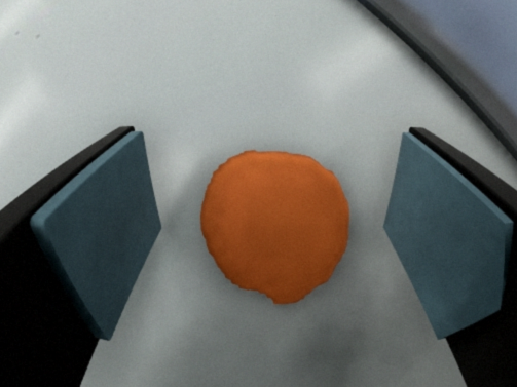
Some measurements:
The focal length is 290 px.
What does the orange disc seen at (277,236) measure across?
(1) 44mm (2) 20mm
1

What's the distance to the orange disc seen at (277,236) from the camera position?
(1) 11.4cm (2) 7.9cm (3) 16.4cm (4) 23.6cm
2

